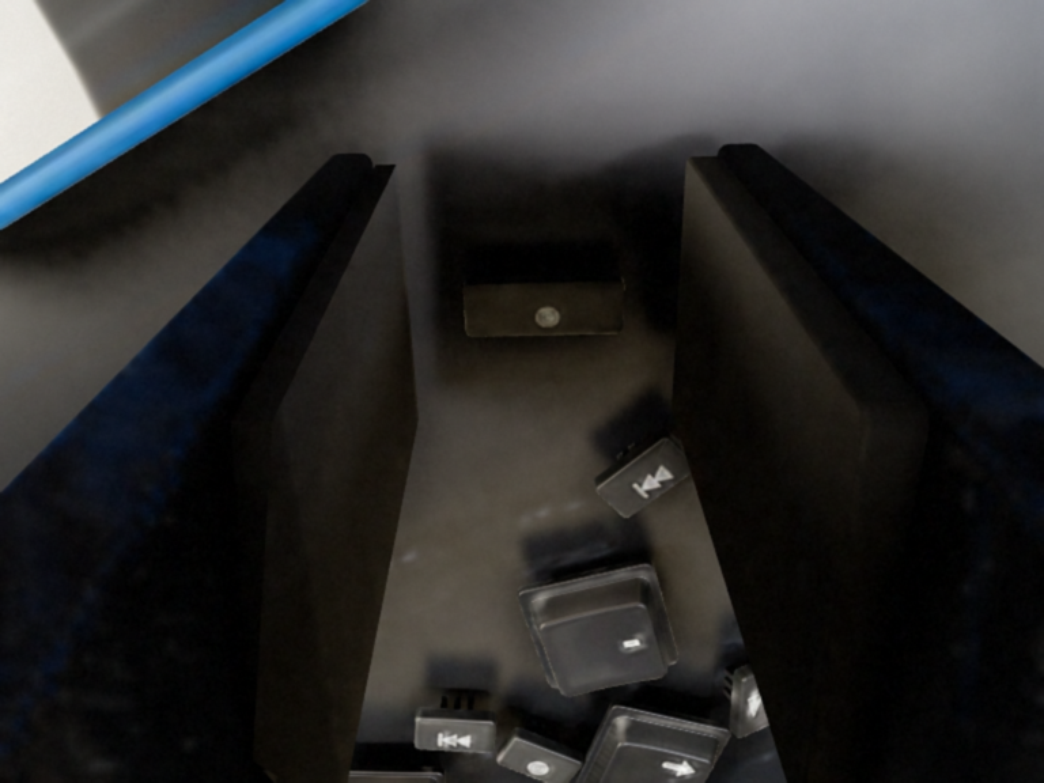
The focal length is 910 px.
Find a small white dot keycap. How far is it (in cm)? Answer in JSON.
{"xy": [558, 763], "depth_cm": 13.1}
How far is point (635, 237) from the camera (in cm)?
10.2
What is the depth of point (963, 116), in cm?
9.6
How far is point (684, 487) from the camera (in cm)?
11.7
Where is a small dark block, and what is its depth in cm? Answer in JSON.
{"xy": [598, 294], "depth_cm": 9.8}
